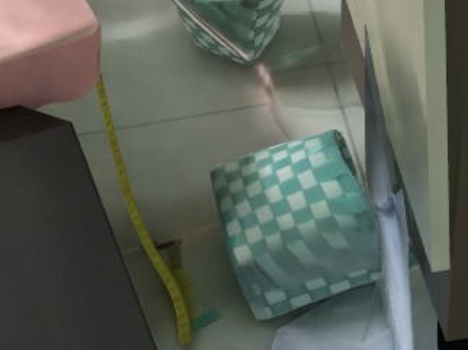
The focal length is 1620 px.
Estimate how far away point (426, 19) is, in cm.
120.8
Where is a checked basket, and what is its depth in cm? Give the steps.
Position in the image: (310, 253)
Opposite edges: (273, 146), (324, 297)
Span in the image = √((324 − 273)² + (297 − 146)²) = 159 px
Physical span ≈ 15.6 cm
Distance from the camera = focal length × physical span / span in the image = 1620 × 15.6 / 159 = 158.9 cm
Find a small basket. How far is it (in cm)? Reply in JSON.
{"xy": [243, 38], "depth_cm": 181.3}
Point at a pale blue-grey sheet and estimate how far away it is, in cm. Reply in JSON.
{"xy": [385, 327], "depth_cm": 157.0}
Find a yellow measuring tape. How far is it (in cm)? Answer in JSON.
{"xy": [157, 260], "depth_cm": 163.3}
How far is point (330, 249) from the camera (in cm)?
155.2
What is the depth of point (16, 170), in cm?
146.8
